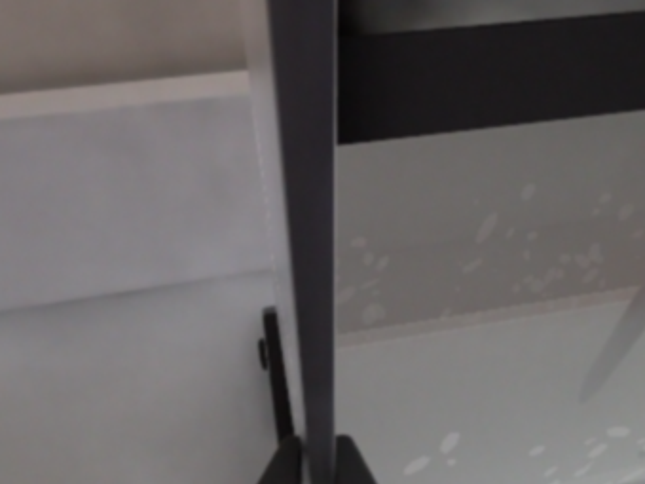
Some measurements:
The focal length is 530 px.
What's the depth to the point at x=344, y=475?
Maybe 8.3 centimeters.
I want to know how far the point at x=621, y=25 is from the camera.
It's about 4.7 centimeters away.
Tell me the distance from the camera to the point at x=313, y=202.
4.5 centimeters.
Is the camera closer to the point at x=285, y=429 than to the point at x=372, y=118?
no
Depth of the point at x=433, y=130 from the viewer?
Roughly 5.2 centimeters.
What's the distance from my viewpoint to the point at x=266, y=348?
The camera is 19.3 centimeters from the point at x=266, y=348.
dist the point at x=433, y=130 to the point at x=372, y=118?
0.7 centimeters
